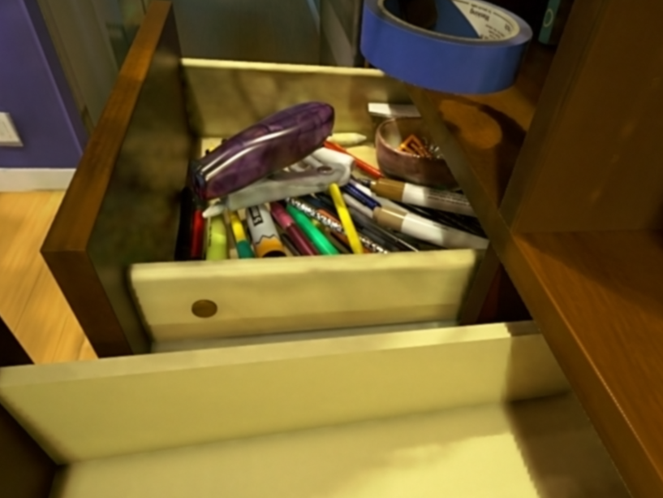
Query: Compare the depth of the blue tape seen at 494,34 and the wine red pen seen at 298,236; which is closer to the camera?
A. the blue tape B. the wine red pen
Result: A. the blue tape
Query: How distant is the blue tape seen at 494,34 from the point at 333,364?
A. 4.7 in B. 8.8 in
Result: B. 8.8 in
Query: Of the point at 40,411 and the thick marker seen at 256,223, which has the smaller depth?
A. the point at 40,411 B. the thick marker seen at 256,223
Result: A. the point at 40,411
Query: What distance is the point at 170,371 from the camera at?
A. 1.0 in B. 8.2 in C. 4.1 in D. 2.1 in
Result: B. 8.2 in
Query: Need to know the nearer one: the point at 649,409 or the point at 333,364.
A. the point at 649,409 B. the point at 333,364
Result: A. the point at 649,409
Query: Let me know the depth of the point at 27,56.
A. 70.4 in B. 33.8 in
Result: A. 70.4 in
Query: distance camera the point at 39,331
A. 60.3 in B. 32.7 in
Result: A. 60.3 in
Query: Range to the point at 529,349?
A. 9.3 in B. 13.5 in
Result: A. 9.3 in
